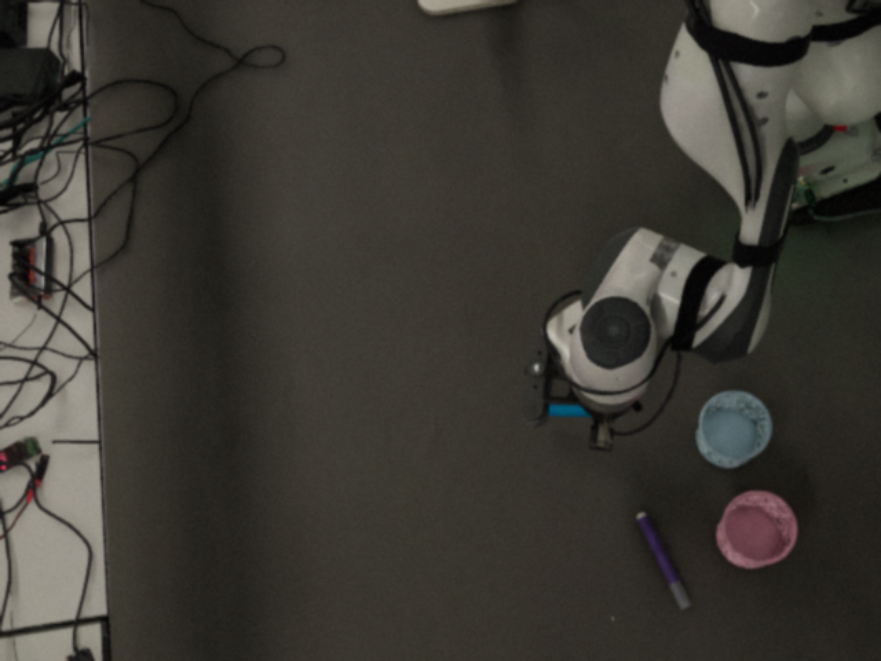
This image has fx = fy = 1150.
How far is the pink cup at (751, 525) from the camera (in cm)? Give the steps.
True size ≈ 8.9 cm
Opposite edges: (729, 503), (783, 557)
Size in the image = √((783 − 729)² + (557 − 503)²) = 76 px
Depth = focal length × true size ÷ size in the image = 1150 × 8.9 ÷ 76 = 134.7 cm
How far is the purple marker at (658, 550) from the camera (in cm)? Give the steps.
True size ≈ 9.7 cm
Opposite edges: (640, 513), (674, 582)
Size in the image = √((674 − 640)² + (582 − 513)²) = 77 px
Depth = focal length × true size ÷ size in the image = 1150 × 9.7 ÷ 77 = 144.9 cm
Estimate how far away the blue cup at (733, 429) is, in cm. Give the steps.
True size ≈ 9.3 cm
Opposite edges: (696, 429), (772, 429)
Size in the image = 772 − 696 = 76 px
Depth = focal length × true size ÷ size in the image = 1150 × 9.3 ÷ 76 = 140.7 cm
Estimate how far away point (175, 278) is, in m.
1.705
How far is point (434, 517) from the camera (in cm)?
155.8
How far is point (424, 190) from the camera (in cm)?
169.5
